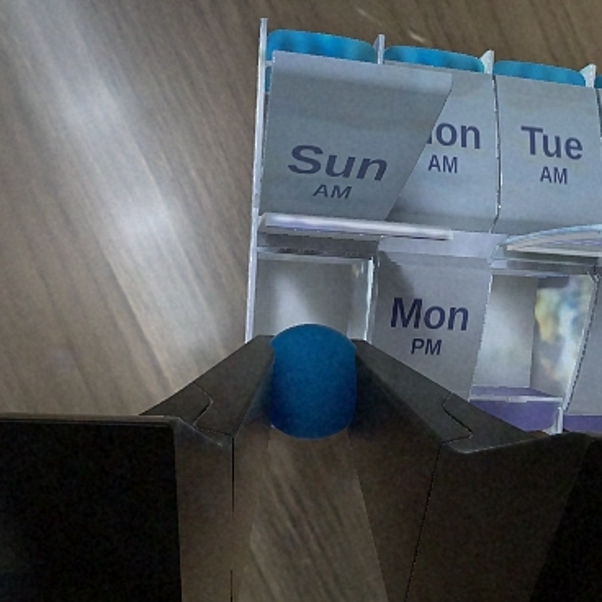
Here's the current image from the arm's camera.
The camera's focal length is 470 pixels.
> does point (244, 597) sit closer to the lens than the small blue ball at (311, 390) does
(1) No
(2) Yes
1
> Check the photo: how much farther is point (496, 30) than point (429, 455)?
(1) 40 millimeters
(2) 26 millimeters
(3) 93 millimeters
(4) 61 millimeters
3
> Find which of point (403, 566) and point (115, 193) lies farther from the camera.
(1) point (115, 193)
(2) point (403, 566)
1
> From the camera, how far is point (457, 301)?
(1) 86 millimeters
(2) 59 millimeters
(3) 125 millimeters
3
